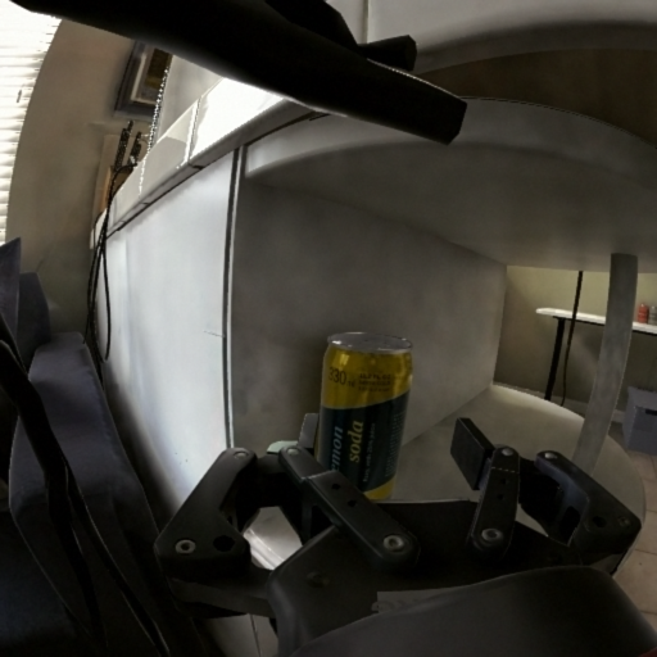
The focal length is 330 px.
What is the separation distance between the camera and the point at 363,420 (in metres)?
0.181

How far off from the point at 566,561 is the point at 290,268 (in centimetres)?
19.9

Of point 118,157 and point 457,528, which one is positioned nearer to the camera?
point 457,528

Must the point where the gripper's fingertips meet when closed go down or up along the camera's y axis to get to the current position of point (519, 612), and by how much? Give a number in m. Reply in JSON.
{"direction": "up", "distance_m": 0.017}

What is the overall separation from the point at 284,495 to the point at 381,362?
9.4 centimetres

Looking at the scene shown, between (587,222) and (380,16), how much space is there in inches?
6.86

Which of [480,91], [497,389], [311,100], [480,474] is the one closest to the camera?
[311,100]

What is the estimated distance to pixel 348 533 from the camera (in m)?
0.070

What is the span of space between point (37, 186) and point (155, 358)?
1001mm

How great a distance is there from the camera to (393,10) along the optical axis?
75 mm

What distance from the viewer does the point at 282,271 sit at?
20.0 cm

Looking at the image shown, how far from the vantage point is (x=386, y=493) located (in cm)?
19.8

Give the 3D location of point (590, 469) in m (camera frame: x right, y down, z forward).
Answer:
(0.274, 0.147, 0.241)

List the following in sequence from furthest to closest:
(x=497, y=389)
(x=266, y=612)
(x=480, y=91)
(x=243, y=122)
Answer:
(x=497, y=389) > (x=243, y=122) > (x=480, y=91) > (x=266, y=612)

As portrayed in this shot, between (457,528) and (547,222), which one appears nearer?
(457,528)

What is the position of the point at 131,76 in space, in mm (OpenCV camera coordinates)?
(-730, -935, 797)

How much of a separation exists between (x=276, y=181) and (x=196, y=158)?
0.064 m

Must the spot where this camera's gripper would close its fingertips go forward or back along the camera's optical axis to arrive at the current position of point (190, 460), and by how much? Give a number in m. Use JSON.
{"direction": "forward", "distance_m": 0.099}

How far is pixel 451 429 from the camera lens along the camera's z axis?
1.290 ft

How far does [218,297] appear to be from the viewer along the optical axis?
0.619 feet

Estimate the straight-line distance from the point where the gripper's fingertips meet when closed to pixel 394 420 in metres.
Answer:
0.023

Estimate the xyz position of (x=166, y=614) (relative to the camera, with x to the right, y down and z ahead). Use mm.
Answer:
(-206, 363, 265)

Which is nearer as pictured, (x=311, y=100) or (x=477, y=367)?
(x=311, y=100)

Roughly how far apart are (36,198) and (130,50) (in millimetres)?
674

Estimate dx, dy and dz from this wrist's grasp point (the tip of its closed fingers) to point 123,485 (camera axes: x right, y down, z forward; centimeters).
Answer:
(-23.0, 10.0, 8.5)

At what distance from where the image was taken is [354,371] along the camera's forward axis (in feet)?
0.586

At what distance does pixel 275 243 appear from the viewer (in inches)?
7.56
